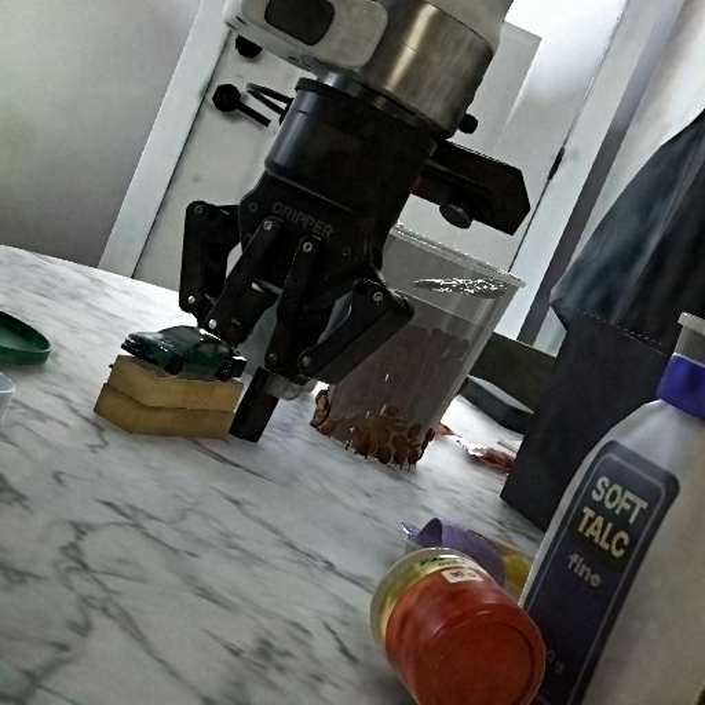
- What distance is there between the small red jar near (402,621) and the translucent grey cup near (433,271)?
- 355 mm or so.
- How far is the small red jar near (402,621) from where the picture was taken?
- It's roughly 465 mm from the lens.
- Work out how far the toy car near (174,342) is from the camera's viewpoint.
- Roughly 672 mm from the viewpoint.
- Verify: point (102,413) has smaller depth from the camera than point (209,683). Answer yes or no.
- No
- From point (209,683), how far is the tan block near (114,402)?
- Somewhere around 259 mm.
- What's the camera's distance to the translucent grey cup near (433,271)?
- That's 794 mm.
